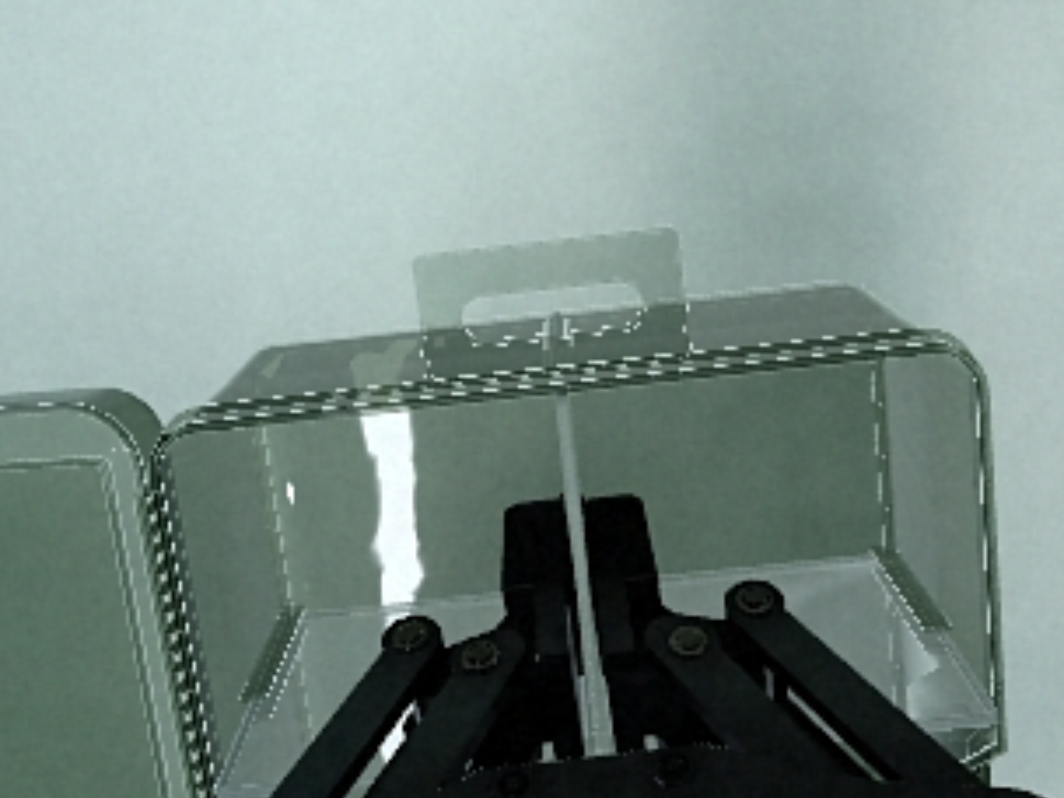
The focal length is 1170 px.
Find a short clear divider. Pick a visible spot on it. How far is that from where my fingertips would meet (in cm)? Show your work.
Where the fingertips would meet: pixel (575, 508), depth: about 17.6 cm
Short clear divider: pixel (572, 488), depth: about 15.5 cm
Forward = object depth - fingertip depth = 15.5 - 17.6 = -2.1 cm
Right of the fingertips: about -0.1 cm
Down from the fingertips: about -0.8 cm
Distance = sqrt(forward^2 + right^2 + down^2) = sqrt((-2.1)^2 + (-0.1)^2 + (-0.8)^2) = 2.2 cm
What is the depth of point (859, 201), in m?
0.20
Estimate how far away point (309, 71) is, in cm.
19.6
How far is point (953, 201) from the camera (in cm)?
19.9
